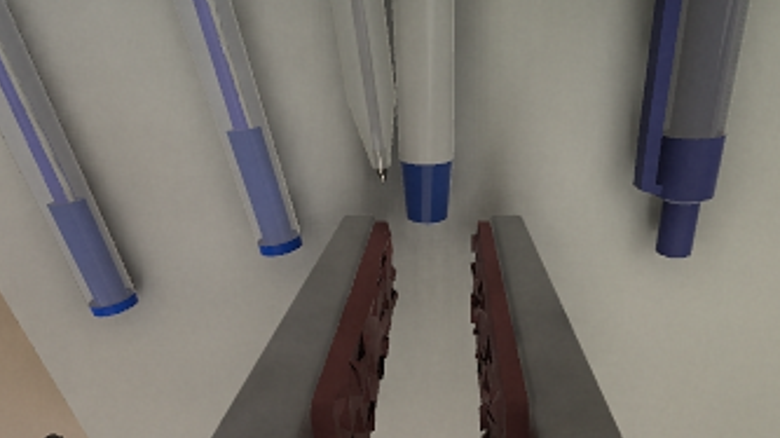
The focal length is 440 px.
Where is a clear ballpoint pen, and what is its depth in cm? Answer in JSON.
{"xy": [10, 83], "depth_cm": 6.4}
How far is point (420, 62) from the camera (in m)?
0.06
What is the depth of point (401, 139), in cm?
6.8
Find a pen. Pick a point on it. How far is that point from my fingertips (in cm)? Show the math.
Where the fingertips would meet: at (433, 263), depth ≈ 7.6 cm
Pen: at (694, 85), depth ≈ 6.4 cm
Forward = object depth - fingertip depth = 6.4 - 7.6 = -1.2 cm
Right of the fingertips ≈ 3.8 cm
Down from the fingertips ≈ -2.6 cm
Straight-line distance = √(forward² + right² + down²) = √((-1.2)² + 3.8² + (-2.6)²) = 4.8 cm
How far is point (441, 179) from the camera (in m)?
0.07
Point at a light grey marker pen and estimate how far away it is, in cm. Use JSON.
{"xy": [434, 22], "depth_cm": 6.0}
